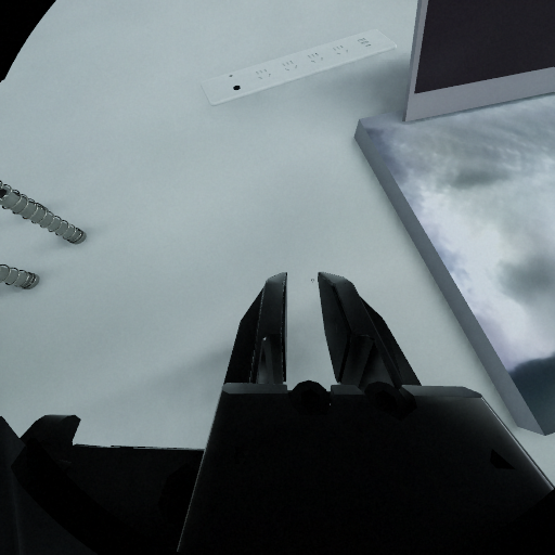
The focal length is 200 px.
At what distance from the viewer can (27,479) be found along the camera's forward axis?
0.010 metres

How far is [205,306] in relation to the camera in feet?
0.562

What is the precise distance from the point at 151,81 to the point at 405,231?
1.360ft

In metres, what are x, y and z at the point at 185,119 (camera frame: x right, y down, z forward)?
(-0.122, -0.209, 0.261)

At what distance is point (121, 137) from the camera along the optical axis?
0.836 ft

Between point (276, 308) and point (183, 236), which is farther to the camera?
point (183, 236)

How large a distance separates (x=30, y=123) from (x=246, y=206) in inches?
13.69

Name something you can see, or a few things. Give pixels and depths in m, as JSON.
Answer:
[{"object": "white socket strip", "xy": [292, 63], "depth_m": 0.291}]

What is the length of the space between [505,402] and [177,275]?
26.9cm

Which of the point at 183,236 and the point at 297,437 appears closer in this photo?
the point at 297,437

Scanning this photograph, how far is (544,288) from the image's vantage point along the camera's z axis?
0.479 feet

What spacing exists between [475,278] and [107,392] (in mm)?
296

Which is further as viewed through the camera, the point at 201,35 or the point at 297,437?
the point at 201,35

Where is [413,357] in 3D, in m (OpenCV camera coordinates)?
(0.104, 0.061, 0.150)

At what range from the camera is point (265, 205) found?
0.206m

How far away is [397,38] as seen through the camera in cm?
30.7

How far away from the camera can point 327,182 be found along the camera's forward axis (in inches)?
8.38

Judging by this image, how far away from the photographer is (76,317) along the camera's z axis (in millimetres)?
173
